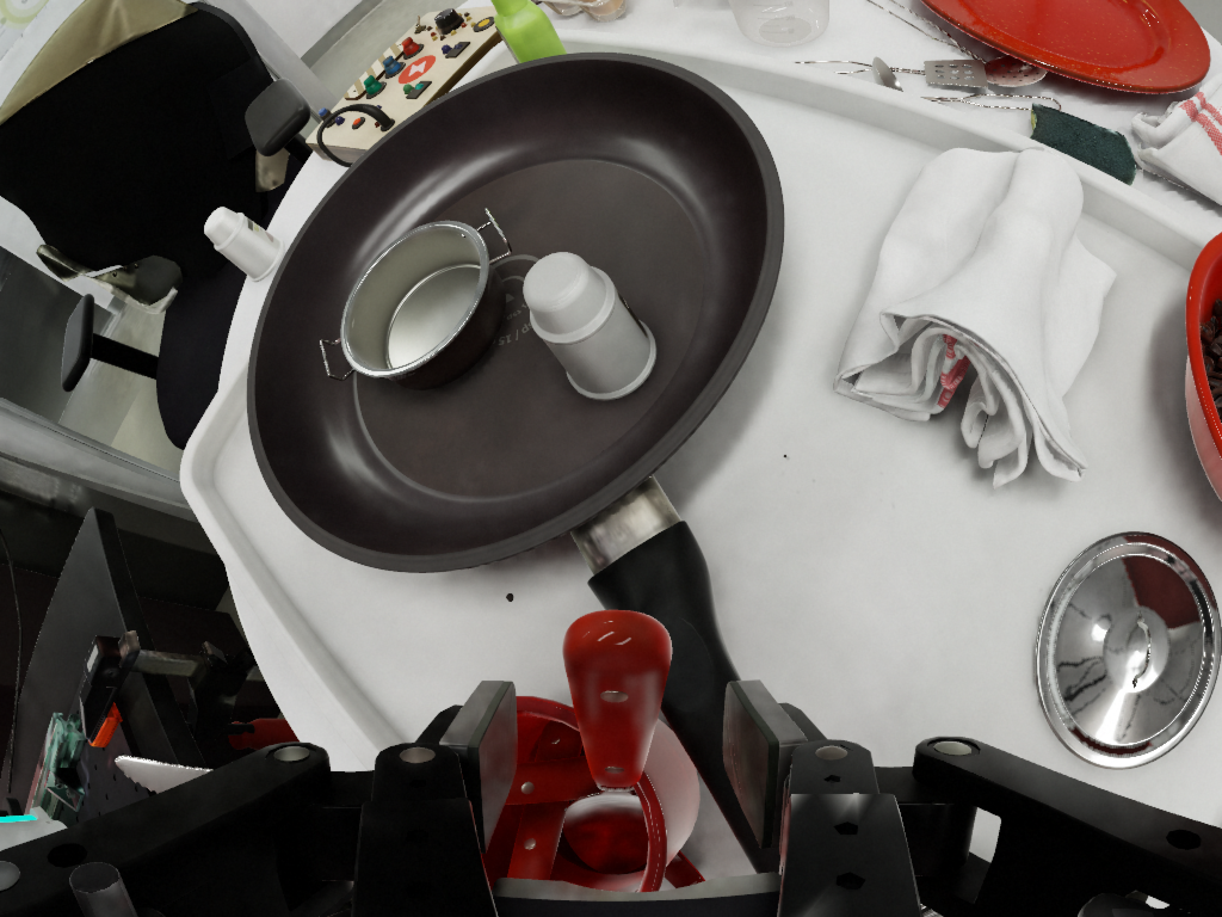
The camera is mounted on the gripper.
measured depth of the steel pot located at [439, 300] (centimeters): 34
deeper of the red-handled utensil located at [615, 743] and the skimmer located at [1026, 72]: skimmer
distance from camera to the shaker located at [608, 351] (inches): 10
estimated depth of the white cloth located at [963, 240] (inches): 9
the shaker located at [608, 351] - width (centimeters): 4
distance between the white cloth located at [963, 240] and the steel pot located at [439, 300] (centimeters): 29
